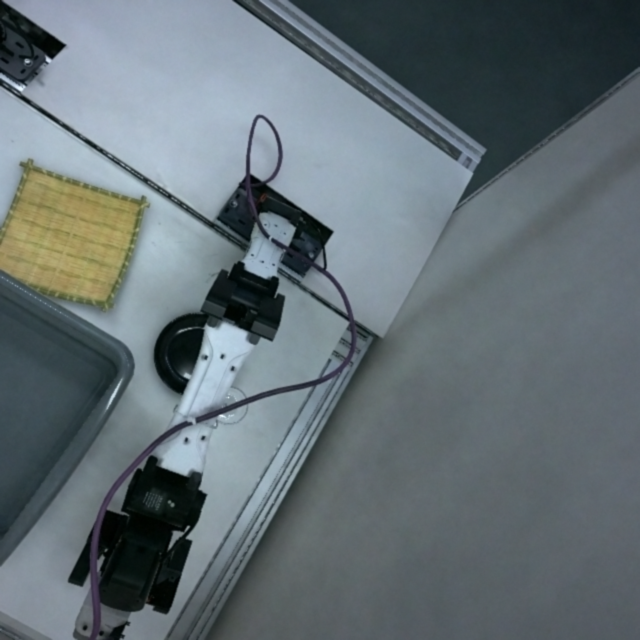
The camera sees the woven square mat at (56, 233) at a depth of 0.944 meters.
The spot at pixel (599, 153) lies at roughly 0.651 meters from the camera.
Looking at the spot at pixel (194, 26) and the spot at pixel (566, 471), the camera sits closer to the spot at pixel (566, 471).
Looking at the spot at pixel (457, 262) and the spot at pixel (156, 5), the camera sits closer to the spot at pixel (457, 262).
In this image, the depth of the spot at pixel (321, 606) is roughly 0.603 meters.
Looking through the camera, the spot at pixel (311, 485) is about 0.910 meters away.
